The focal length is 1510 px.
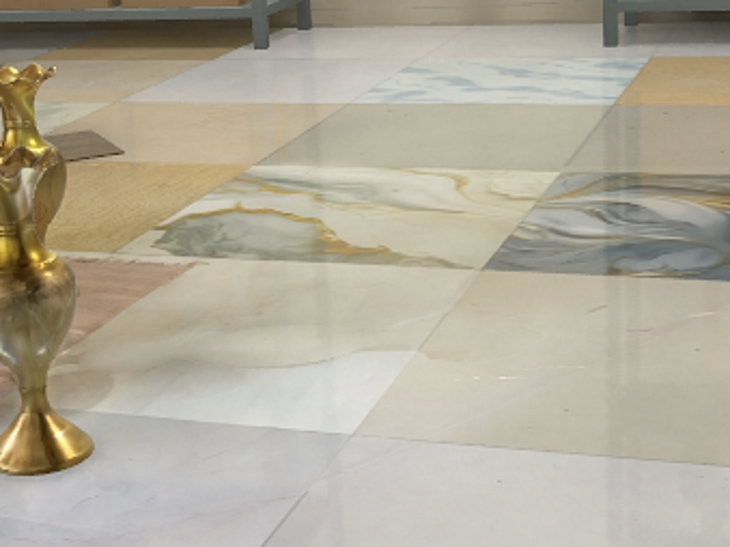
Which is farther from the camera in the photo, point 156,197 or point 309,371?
point 156,197

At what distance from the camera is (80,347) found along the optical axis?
1.975 metres

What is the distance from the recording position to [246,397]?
178.0 cm

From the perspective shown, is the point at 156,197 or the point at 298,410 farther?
the point at 156,197

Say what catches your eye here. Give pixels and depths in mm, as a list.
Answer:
- brass vase [26,326]: 1550 mm

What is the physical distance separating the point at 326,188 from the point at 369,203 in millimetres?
145

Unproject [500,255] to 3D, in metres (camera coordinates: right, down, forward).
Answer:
(0.203, -0.028, 2.273)

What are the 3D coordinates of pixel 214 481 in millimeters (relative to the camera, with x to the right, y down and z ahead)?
(-156, 215, 1563)

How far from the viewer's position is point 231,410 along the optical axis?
174.4 cm

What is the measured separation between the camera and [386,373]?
1831 mm

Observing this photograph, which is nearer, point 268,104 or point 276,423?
point 276,423

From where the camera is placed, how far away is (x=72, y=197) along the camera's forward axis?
2.766m

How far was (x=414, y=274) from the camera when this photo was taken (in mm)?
2204

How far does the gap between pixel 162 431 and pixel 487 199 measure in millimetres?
1042

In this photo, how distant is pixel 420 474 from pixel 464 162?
4.501ft

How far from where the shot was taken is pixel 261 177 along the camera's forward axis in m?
2.829

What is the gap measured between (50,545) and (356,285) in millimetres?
820

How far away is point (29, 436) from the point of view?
161.1 cm
